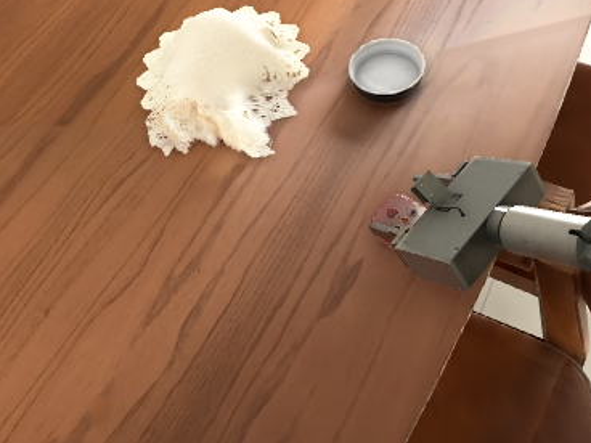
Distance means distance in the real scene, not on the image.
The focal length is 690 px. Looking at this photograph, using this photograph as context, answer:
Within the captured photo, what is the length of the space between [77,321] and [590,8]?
0.865 m

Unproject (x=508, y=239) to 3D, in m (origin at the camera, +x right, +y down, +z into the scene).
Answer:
(0.207, 0.017, 0.674)

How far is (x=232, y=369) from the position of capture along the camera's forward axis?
0.825 metres

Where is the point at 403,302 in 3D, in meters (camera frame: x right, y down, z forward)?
(0.130, 0.096, 0.835)

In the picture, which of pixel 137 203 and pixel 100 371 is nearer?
pixel 100 371

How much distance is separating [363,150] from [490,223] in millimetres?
298

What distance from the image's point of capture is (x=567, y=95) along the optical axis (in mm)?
1283

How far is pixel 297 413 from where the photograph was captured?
2.586 feet

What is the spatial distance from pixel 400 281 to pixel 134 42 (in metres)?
0.615

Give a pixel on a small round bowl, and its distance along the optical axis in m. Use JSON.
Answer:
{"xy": [391, 82], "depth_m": 1.007}

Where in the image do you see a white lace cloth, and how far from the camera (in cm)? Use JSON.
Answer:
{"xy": [244, 66], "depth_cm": 100.7}

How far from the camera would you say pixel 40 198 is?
3.268 feet

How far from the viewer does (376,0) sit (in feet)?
3.625

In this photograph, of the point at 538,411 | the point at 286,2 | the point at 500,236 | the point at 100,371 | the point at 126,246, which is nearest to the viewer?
the point at 500,236

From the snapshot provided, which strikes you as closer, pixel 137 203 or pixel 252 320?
pixel 252 320

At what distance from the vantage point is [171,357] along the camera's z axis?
2.769ft

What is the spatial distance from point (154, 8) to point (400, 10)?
42.3 cm

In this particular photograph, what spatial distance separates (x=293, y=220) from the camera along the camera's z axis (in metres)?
0.915

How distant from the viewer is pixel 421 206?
0.871 meters
